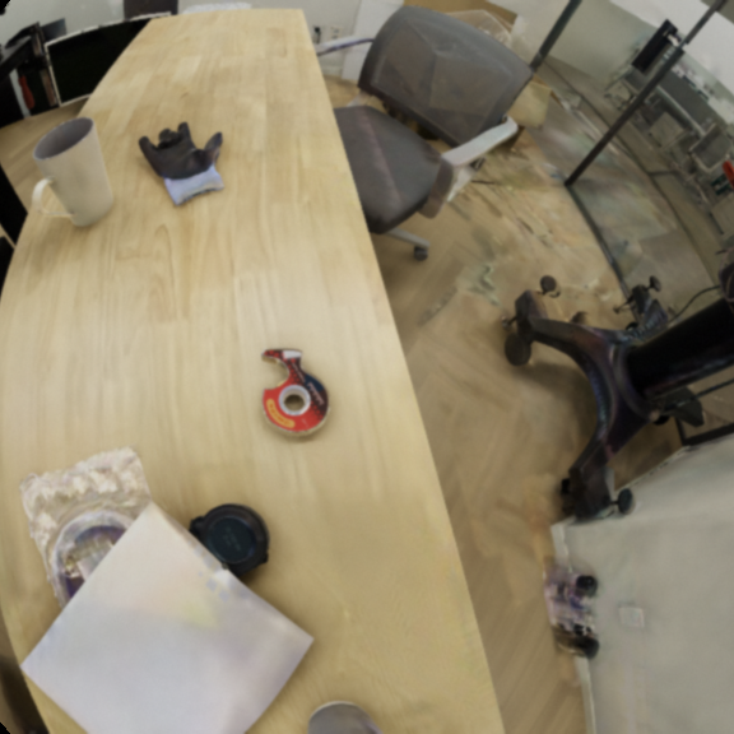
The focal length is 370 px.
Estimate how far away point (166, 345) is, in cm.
32.4
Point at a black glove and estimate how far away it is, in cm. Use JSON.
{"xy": [193, 173], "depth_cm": 39.3}
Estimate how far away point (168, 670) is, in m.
0.193
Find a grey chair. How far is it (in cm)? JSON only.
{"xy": [407, 54], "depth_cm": 78.4}
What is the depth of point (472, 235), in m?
1.493
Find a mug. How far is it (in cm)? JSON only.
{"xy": [63, 170], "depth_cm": 24.3}
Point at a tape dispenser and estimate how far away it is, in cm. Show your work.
Location: (298, 385)
Endpoints: (262, 391), (328, 391)
Span in pixels = 328 − 262 = 66 px
Actual span ≈ 6.2 cm
Depth = focal length × actual span ÷ span in pixels = 370 × 6.2 ÷ 66 = 34.8 cm
